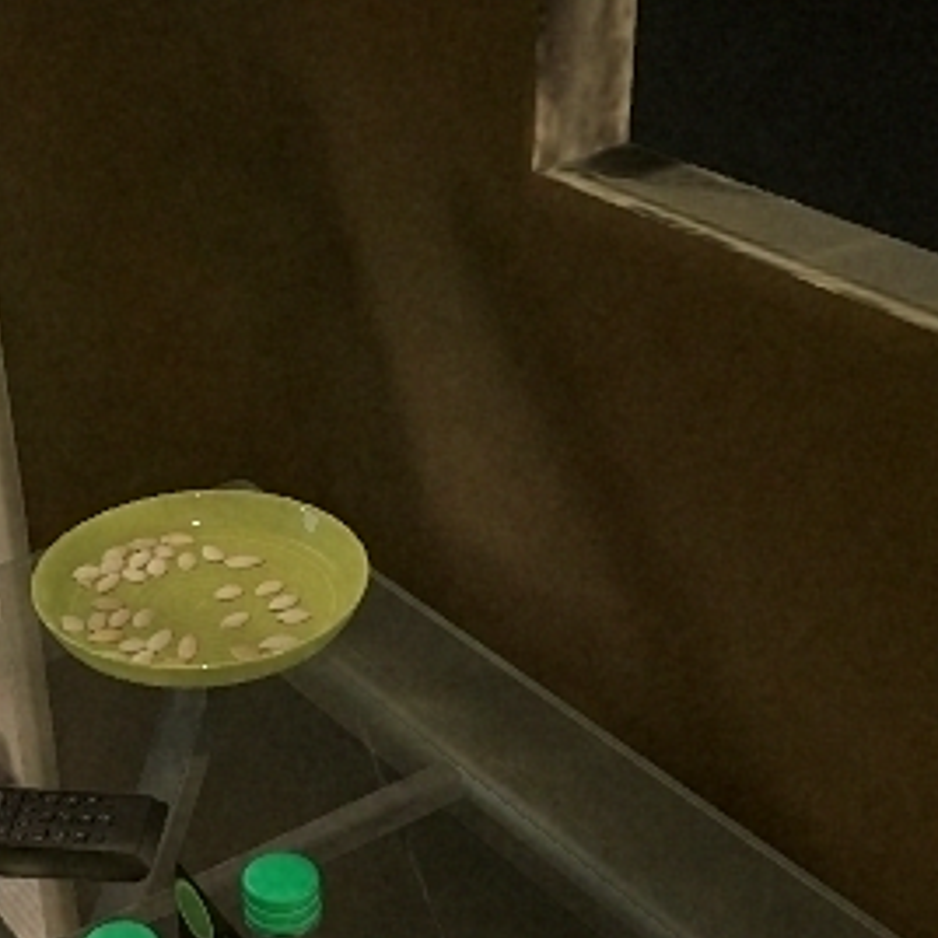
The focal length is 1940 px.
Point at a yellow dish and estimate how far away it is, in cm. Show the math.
Position in the image: (288, 544)
Endpoints: (32, 589), (363, 589)
Apparent size = 363 - 32 = 331 px
Physical size ≈ 18.4 cm
Depth = focal length * physical size / apparent size = 1940 * 18.4 / 331 = 107.8 cm
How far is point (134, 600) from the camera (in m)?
1.089
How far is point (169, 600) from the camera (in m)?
1.087
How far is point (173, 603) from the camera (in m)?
1.084
